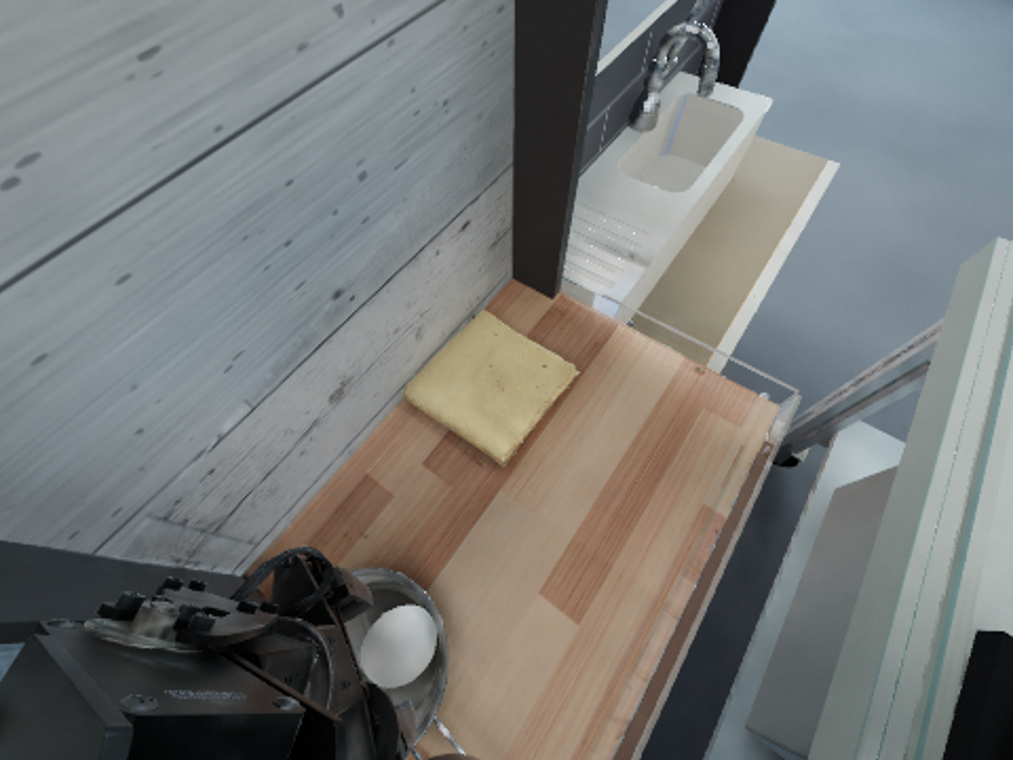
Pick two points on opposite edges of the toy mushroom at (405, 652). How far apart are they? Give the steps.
Real size ≈ 4.1 cm
Edge pixels: (375, 622), (424, 671)
Apparent size = √((424 − 375)² + (671 − 622)²) = 69 px
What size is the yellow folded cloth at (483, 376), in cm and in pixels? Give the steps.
Real size ≈ 10.0 cm
Edge pixels: (445, 346), (538, 420)
Apparent size = √((538 − 445)² + (420 − 346)²) = 119 px
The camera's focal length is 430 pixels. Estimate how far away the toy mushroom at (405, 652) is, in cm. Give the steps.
Distance = focal length × real size / apparent size = 430 × 4.1 / 69 = 25.6 cm
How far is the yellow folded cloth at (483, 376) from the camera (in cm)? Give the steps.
Distance = focal length × real size / apparent size = 430 × 10.0 / 119 = 36.1 cm
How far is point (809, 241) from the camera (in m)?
1.086
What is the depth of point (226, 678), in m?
0.074
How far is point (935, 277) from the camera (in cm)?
101.3
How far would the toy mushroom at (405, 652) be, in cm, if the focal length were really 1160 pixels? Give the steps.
Distance = focal length × real size / apparent size = 1160 × 4.1 / 69 = 68.9 cm
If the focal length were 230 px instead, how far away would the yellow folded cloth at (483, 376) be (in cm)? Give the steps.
Distance = focal length × real size / apparent size = 230 × 10.0 / 119 = 19.3 cm
